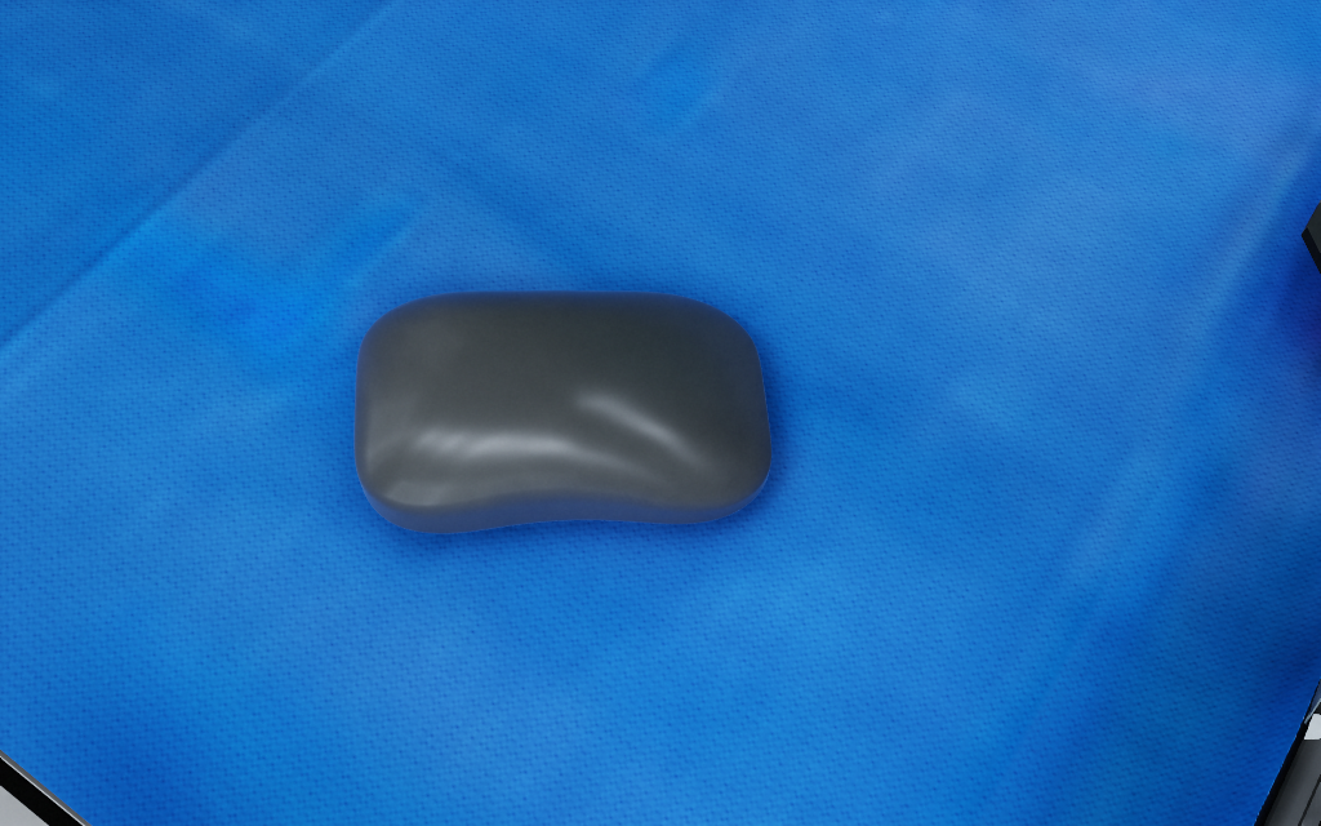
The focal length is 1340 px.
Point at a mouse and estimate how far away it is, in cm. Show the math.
Pixel: (519, 452)
Opposite edges: (355, 416), (766, 399)
Apparent size = √((766 − 355)² + (416 − 399)²) = 411 px
Actual size ≈ 10.3 cm
Distance from the camera = focal length × actual size / apparent size = 1340 × 10.3 / 411 = 33.6 cm
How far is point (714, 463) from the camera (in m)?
0.33
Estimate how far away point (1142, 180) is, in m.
0.41
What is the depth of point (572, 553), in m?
0.34
